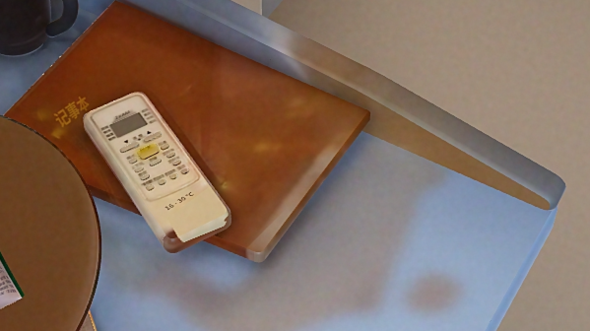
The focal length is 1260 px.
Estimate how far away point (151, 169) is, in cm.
95.6
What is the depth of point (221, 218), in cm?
92.5
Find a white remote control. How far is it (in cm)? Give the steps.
Position in the image: (185, 192)
Edges: (126, 191), (186, 150)
Size in pixels = √((186 − 126)² + (191 − 150)²) = 73 px
True size ≈ 5.6 cm
Distance = focal length × true size ÷ size in pixels = 1260 × 5.6 ÷ 73 = 96.7 cm
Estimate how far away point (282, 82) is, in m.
1.040
